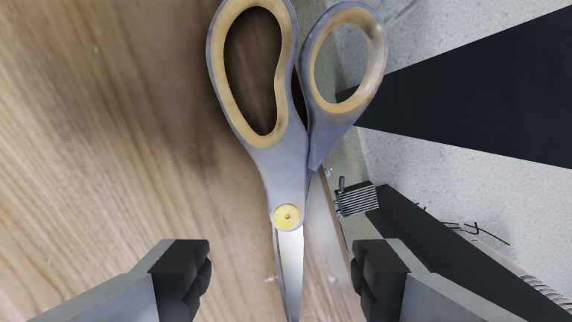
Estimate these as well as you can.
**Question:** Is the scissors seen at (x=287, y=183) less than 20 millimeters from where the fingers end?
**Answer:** no

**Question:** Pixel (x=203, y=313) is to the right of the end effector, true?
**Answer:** no

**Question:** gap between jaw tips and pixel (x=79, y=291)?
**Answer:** 154 millimeters

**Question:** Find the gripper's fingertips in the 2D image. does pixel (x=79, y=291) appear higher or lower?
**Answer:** lower

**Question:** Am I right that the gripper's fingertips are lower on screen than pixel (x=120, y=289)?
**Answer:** no

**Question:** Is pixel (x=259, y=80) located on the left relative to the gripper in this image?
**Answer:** yes

